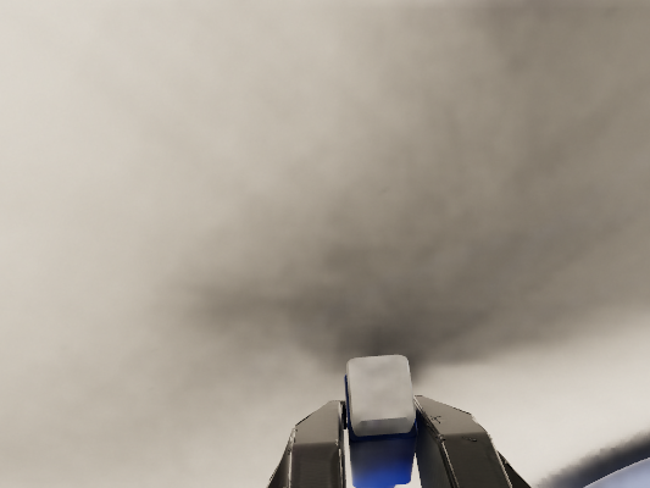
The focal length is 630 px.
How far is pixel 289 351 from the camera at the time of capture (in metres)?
0.12

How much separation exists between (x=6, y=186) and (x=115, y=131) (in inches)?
0.75

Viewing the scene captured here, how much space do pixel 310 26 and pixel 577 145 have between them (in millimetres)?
42

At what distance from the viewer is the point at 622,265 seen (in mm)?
109

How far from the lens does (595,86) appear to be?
0.262 ft

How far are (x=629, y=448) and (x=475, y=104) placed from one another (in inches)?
5.30

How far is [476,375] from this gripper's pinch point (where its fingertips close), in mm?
27

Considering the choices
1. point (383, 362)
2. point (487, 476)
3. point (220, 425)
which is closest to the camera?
point (487, 476)

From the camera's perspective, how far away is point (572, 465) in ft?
0.59

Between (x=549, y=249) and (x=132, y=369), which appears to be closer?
(x=549, y=249)

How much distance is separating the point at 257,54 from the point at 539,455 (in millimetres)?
144

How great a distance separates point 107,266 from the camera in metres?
0.10

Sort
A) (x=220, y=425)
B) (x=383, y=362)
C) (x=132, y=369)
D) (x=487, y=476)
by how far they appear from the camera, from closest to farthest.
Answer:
(x=487, y=476) → (x=383, y=362) → (x=132, y=369) → (x=220, y=425)

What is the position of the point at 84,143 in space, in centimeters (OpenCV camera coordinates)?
(-3.1, -1.3, 8.3)

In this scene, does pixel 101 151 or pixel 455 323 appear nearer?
pixel 101 151

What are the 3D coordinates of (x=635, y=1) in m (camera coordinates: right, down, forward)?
(0.036, -0.028, 0.071)

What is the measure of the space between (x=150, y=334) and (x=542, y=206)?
0.07 m

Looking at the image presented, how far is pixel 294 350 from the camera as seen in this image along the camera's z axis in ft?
0.41

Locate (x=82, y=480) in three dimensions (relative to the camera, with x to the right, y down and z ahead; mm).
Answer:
(-64, 62, 167)

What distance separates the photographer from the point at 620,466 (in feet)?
0.60

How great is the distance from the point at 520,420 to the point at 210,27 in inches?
4.87

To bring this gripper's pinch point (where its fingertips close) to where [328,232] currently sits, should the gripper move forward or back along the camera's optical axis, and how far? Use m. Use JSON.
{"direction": "back", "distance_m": 0.024}

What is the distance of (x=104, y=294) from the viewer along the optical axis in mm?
107

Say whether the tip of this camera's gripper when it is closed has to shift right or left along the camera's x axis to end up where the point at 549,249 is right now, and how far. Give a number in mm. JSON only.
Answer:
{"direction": "right", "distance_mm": 28}

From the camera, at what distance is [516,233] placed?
101 millimetres

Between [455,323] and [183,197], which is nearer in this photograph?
[183,197]

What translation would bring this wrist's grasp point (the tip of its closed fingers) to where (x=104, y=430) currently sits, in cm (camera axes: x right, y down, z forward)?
(-6.1, 1.1, 2.3)
